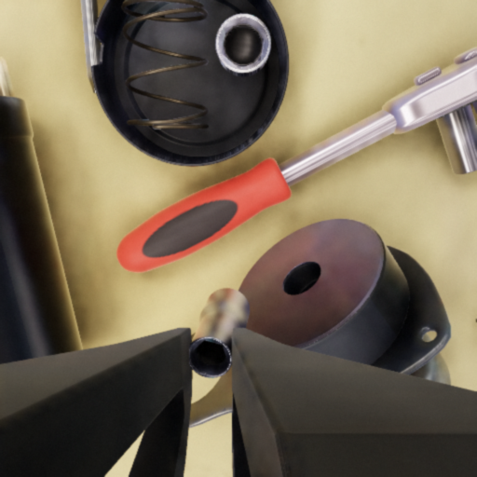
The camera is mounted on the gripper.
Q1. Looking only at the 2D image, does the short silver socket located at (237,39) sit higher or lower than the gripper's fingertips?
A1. higher

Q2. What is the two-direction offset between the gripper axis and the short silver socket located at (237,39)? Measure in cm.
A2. 1 centimeter to the right and 7 centimeters up

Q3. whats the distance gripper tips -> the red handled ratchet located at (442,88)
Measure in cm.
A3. roughly 12 centimeters

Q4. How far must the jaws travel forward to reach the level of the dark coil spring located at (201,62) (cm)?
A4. roughly 7 centimeters

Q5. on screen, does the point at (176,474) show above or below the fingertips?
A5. below

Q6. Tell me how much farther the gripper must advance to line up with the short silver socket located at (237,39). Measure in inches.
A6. roughly 3 inches

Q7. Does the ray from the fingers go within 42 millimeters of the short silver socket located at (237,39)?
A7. no

